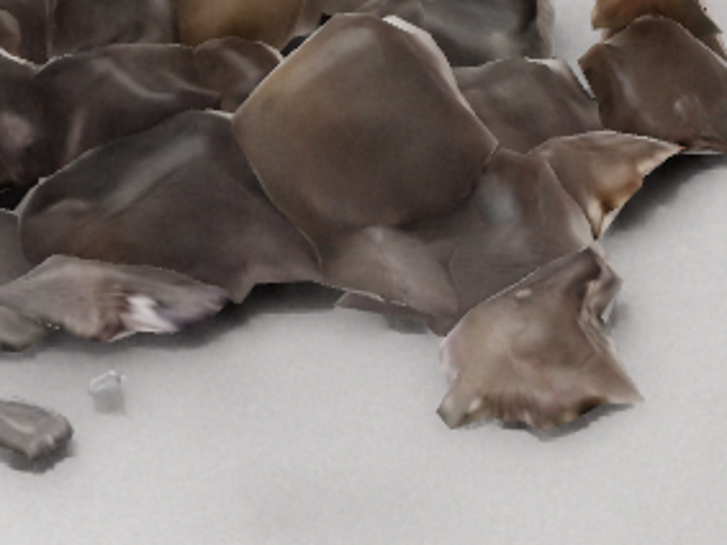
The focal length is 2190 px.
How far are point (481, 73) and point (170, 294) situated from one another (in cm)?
6.7

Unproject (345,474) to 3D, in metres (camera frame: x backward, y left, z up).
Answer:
(-0.335, 0.003, -0.031)

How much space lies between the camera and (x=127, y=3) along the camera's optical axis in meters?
0.39

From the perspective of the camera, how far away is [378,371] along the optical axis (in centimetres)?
35.0

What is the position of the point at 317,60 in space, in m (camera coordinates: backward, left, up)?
(-0.342, 0.007, 0.033)

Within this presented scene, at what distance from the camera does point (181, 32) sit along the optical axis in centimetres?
38.4

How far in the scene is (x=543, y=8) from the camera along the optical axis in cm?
39.9

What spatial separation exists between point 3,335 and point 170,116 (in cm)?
4.5

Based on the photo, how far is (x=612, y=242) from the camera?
36.8 cm

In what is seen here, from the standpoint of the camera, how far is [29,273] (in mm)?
351

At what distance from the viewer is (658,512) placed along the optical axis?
32.9cm

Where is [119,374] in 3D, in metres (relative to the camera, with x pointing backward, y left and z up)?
(-0.351, 0.039, -0.016)

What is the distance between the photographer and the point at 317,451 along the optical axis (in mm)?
339

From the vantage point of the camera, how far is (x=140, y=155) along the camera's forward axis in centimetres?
35.6
